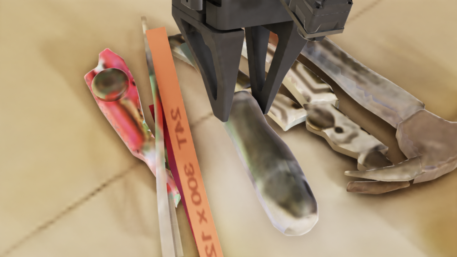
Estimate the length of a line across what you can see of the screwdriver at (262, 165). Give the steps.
True size ≈ 3.3 cm
Opposite edges: (246, 174), (291, 152)
Size in pixels = √((291 - 246)² + (174 - 152)²) = 50 px
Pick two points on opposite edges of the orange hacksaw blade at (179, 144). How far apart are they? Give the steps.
True size ≈ 1.5 cm
Opposite edges: (172, 146), (192, 141)
Size in pixels = √((192 - 172)² + (146 - 141)²) = 21 px
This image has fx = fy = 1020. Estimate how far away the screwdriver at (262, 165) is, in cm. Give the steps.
Depth = focal length × true size / size in pixels = 1020 × 3.3 / 50 = 67.3 cm
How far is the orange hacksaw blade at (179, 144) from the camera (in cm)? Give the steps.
Depth = focal length × true size / size in pixels = 1020 × 1.5 / 21 = 72.9 cm
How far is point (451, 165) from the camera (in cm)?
68.4
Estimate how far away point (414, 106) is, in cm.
70.2
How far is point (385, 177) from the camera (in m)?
0.672
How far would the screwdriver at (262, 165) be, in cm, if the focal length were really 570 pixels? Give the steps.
Depth = focal length × true size / size in pixels = 570 × 3.3 / 50 = 37.6 cm
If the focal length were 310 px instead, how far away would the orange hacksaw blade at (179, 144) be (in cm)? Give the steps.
Depth = focal length × true size / size in pixels = 310 × 1.5 / 21 = 22.1 cm
